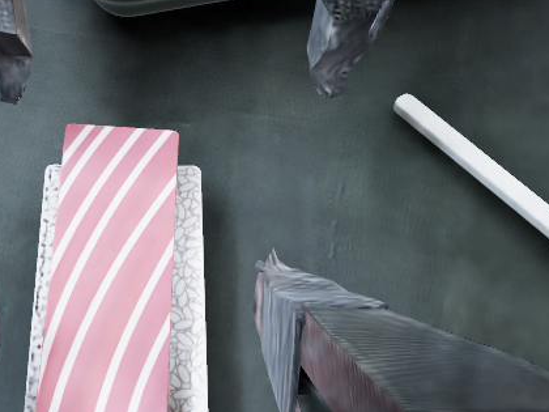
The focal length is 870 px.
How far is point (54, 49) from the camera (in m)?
0.25
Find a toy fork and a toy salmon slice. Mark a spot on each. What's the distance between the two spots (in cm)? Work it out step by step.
Toy fork: pixel (496, 178), depth: about 21.9 cm
Toy salmon slice: pixel (133, 207), depth: about 18.3 cm
Offset across the image: about 9.0 cm
Depth offset = 21.9 - 18.3 = 3.6 cm
Straight-line distance = sqrt(offset across the image^2 + depth offset^2) = sqrt(9.0^2 + 3.6^2) = 9.7 cm
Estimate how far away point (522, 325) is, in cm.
20.6
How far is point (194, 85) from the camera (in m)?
0.24
